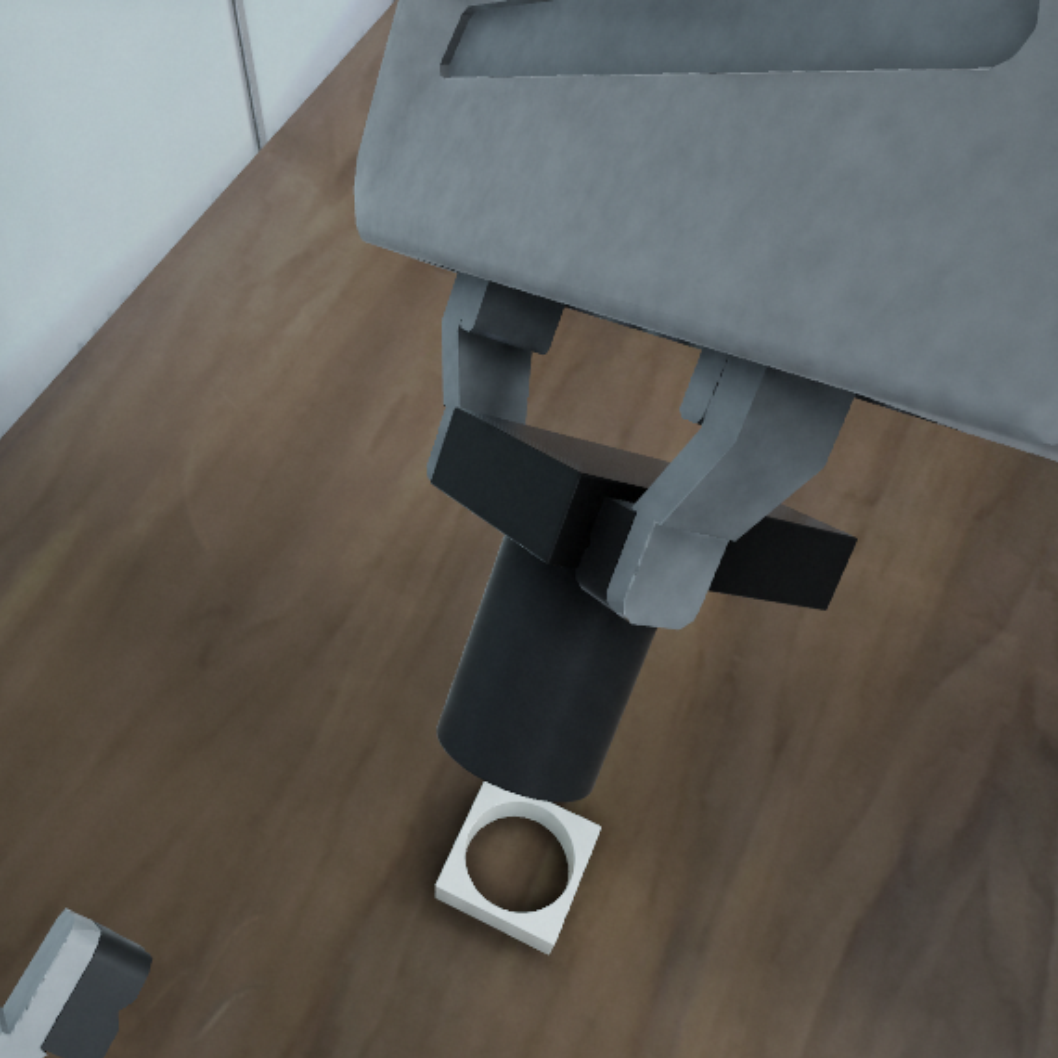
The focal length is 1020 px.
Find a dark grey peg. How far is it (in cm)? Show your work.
Pixel: (585, 665)
Endpoints: (525, 796), (553, 432)
Apparent span = √((553 - 525)² + (796 - 432)²) = 365 px
Real span ≈ 7.3 cm
Distance = focal length · real span / apparent span = 1020 · 7.3 / 365 = 20.4 cm
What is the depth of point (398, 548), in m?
0.475
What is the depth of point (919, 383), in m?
0.120
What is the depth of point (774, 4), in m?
0.152
